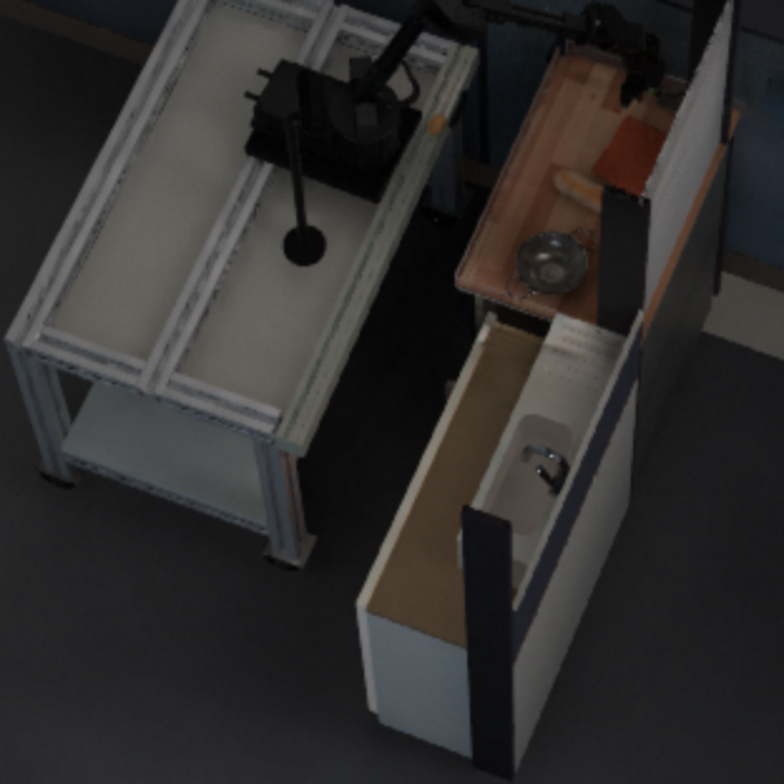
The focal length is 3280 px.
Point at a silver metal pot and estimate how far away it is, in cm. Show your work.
Position in the image: (546, 252)
Opposite edges: (515, 266), (588, 266)
Span in pixels = 588 - 515 = 73 px
Actual span ≈ 9.8 cm
Distance from the camera = focal length × actual span / span in pixels = 3280 × 9.8 / 73 = 440.3 cm
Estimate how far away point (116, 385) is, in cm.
439.3
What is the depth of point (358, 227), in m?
4.519
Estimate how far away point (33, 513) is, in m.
4.839
